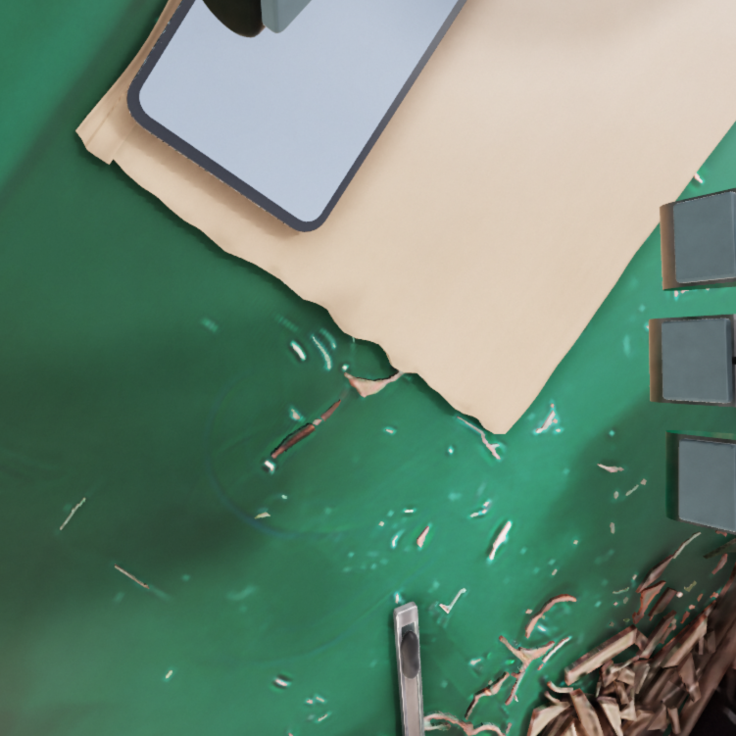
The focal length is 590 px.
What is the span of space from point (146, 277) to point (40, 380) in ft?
0.163

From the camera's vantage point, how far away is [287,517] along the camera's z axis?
262mm

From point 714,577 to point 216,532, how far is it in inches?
14.37

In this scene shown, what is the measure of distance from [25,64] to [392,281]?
0.140m

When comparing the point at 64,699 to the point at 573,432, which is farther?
the point at 573,432

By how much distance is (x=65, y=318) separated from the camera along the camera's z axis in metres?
0.200

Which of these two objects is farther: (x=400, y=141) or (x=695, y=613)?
(x=695, y=613)

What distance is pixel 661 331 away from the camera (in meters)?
0.166

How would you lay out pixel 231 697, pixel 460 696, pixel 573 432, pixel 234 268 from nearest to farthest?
pixel 234 268 < pixel 231 697 < pixel 573 432 < pixel 460 696

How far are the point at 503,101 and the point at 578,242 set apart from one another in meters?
0.075

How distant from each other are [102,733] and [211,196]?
0.230 meters

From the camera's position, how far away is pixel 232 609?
266 mm

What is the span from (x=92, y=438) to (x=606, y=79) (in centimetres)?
25.1

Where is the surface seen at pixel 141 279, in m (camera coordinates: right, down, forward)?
(-0.079, -0.031, 0.205)

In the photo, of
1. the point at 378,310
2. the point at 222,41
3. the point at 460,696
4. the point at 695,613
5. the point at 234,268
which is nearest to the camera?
the point at 222,41

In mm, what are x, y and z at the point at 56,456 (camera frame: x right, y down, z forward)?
(-111, 31, 214)

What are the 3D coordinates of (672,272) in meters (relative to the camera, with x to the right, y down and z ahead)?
(0.086, -0.027, 0.163)

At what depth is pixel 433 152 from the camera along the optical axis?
0.736 ft

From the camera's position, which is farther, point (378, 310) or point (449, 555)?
point (449, 555)

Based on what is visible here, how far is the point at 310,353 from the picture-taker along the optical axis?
0.785 ft

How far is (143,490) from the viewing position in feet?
0.760

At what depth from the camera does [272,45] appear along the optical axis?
0.604ft

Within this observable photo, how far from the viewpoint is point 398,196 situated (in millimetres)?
225
